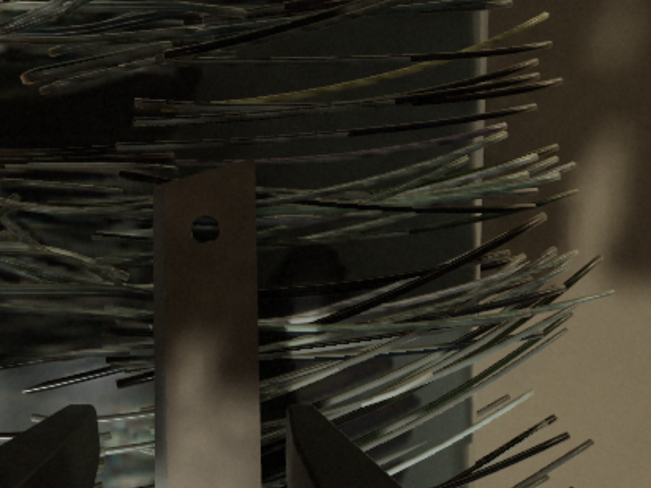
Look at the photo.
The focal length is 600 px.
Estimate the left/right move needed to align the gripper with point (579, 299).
8.5 centimeters to the right
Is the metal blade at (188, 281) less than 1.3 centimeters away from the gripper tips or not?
no
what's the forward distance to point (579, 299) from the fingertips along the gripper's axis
approximately 4.5 centimeters
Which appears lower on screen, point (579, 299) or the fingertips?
the fingertips
